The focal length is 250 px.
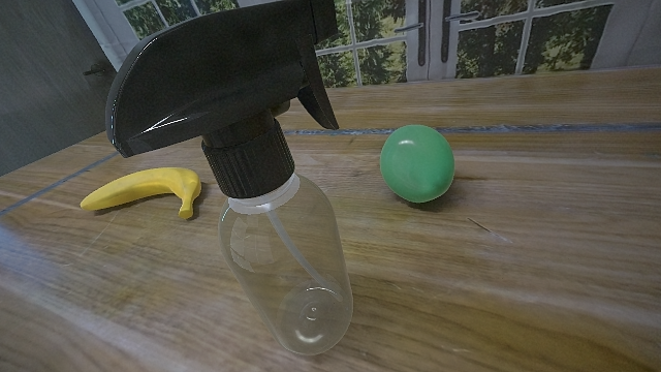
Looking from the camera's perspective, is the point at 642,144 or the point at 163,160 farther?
the point at 163,160

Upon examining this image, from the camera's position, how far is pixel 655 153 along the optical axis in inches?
10.15

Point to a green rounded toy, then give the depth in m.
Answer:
(410,149), 0.223 m

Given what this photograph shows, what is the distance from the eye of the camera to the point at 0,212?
15.29 inches

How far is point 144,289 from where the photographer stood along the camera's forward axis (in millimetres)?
222

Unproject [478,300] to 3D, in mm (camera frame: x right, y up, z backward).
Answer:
(101, -77, -169)

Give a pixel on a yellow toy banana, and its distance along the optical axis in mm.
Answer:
[191,189], 311 mm

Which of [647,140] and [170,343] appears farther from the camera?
[647,140]

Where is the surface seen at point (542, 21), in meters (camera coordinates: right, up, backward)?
(0.392, 0.304, -0.461)

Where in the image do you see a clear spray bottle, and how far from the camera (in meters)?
(286, 270), 0.102 meters

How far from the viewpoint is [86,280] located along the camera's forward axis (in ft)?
0.795

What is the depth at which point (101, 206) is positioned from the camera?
1.081ft

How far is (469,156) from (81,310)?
42.2 cm

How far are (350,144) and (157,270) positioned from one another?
0.933ft

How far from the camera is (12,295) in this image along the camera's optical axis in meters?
0.242

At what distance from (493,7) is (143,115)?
0.623m

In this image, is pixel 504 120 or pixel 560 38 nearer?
pixel 504 120

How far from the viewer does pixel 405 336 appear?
15.9cm

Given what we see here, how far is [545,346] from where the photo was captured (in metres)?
0.143
